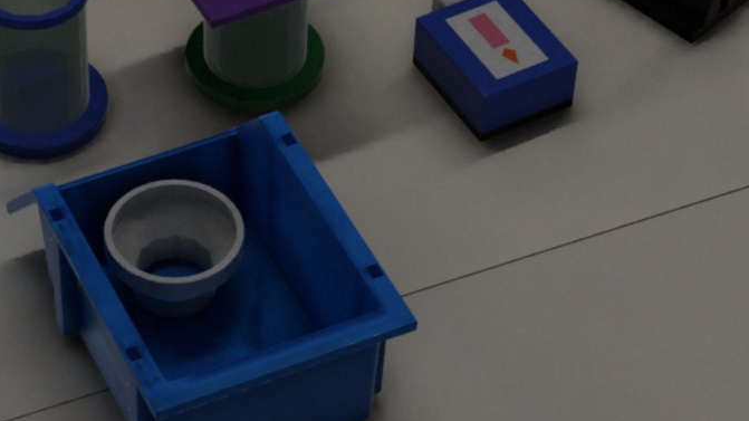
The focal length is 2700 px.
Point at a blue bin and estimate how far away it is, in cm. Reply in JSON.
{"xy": [198, 388], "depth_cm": 111.7}
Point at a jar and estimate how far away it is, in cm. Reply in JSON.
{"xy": [44, 72], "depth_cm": 128.8}
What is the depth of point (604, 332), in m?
1.238
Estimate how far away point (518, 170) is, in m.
1.311
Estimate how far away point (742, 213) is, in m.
1.290
